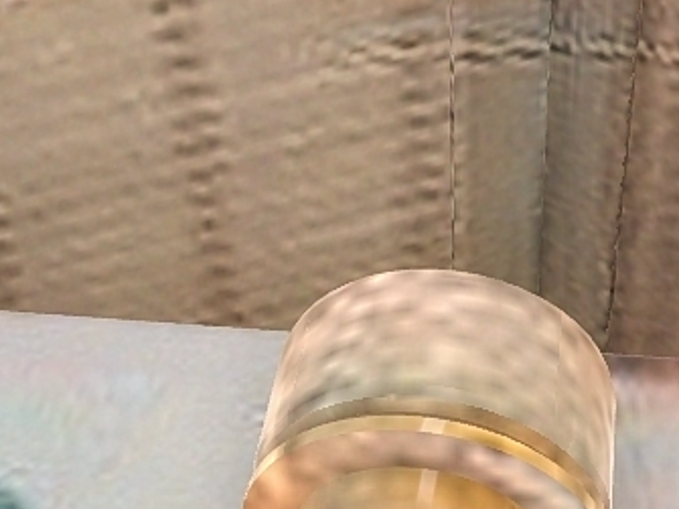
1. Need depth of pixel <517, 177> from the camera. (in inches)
It's roughly 19.1 inches from the lens.
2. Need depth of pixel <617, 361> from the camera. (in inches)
It's 9.0 inches away.
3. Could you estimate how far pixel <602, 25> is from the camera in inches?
Its depth is about 17.4 inches.
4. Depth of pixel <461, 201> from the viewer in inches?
Approximately 19.1 inches.
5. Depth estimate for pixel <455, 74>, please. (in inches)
Depth: 17.7 inches.
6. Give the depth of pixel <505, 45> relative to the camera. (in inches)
Around 17.6 inches.
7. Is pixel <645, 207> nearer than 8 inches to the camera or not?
no
